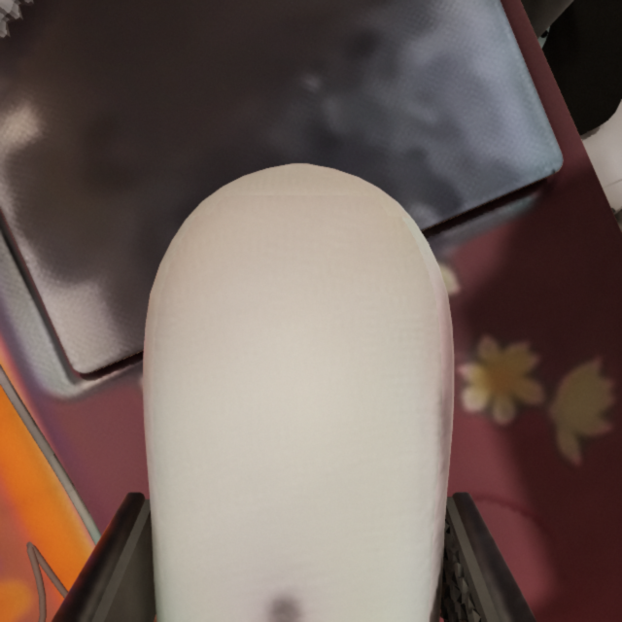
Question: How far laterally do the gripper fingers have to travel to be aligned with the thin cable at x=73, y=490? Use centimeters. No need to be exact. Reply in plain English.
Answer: Approximately 8 cm to the left.

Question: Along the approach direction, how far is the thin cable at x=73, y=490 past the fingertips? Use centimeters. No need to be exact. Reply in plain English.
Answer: That'd be 7 cm.

